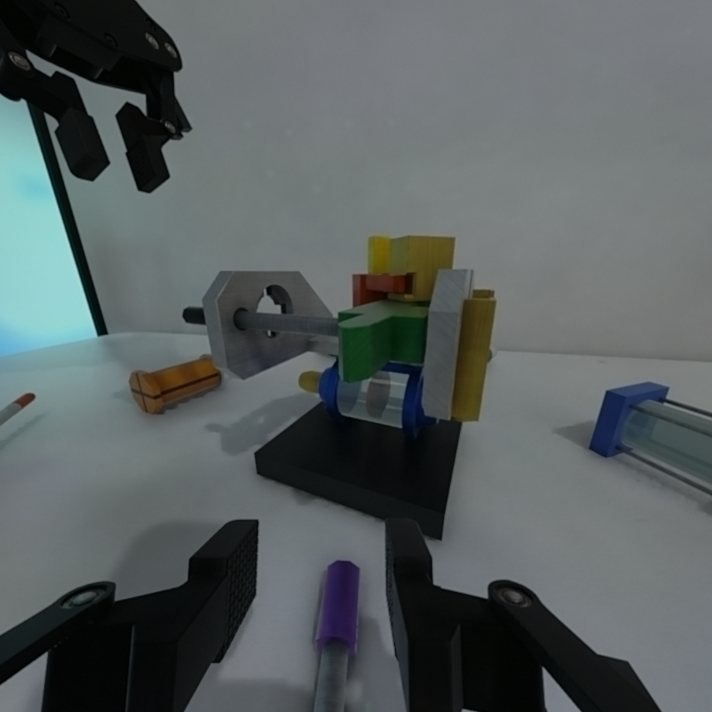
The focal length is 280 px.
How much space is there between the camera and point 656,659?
0.289ft

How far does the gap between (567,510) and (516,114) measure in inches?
18.61

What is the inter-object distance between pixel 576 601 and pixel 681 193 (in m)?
0.513

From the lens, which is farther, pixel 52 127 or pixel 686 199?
pixel 52 127

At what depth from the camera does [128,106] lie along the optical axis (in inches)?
5.40

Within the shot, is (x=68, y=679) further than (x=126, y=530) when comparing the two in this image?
No

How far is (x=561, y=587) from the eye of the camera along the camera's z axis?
0.110 metres

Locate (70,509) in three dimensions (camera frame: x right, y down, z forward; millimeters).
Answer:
(-154, 84, 150)

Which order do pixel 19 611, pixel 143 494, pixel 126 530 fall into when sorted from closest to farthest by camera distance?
1. pixel 19 611
2. pixel 126 530
3. pixel 143 494

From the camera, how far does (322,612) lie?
0.093 m

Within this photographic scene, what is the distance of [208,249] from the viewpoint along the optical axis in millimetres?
539

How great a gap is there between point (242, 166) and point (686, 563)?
0.639 meters

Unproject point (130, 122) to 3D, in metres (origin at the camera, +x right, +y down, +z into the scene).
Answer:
(-0.108, -0.111, 0.139)

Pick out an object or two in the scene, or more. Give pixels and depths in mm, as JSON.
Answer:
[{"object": "orange cylinder", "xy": [177, 383], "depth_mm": 260}, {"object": "mechanical component", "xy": [355, 446], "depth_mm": 172}, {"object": "pin", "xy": [340, 643], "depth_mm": 85}, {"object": "bar", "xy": [250, 321], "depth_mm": 128}]

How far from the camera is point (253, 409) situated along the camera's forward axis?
0.261 m

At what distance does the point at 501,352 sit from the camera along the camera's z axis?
43.7 cm

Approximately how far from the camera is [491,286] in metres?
0.441

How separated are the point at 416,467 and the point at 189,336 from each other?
1.838 ft
